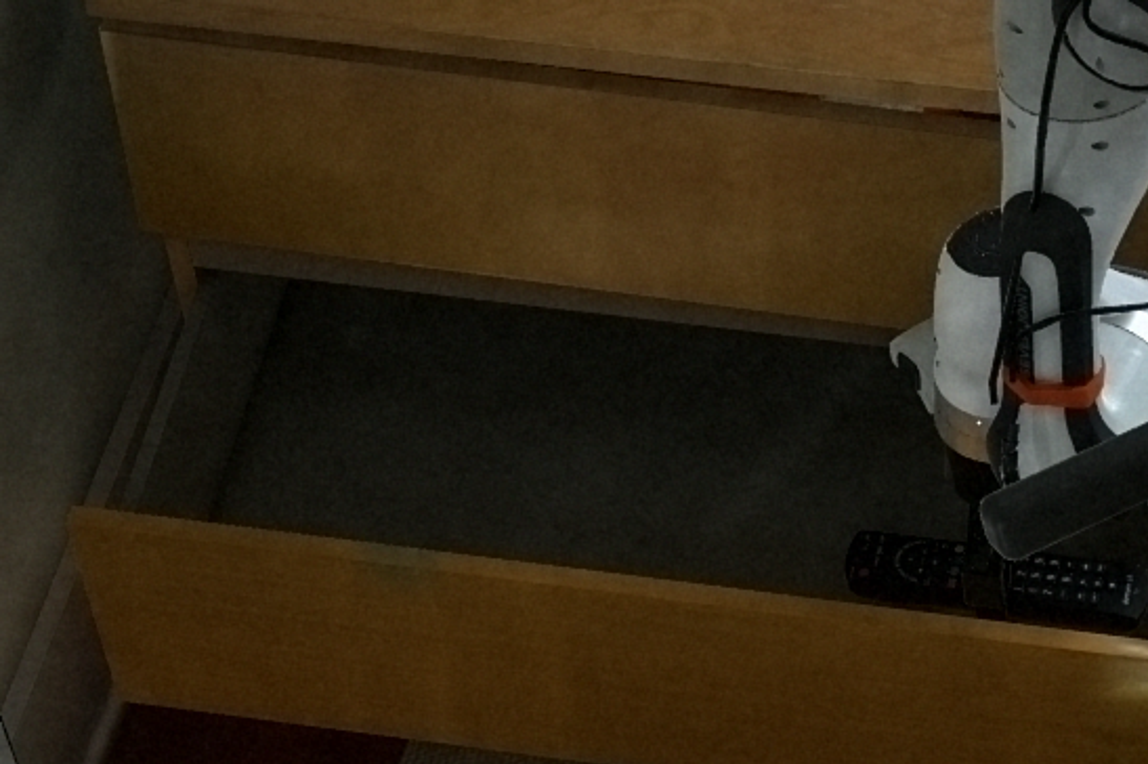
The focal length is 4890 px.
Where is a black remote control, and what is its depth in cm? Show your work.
Location: (1115, 607)
Opposite edges: (1075, 627), (1083, 558)
Size in the image = √((1083 − 1075)² + (627 − 558)²) = 69 px
Actual size ≈ 5.1 cm
Depth = focal length × actual size ÷ size in the image = 4890 × 5.1 ÷ 69 = 361.4 cm
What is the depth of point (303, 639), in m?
3.457
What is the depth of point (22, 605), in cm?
370.6
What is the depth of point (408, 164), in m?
3.416
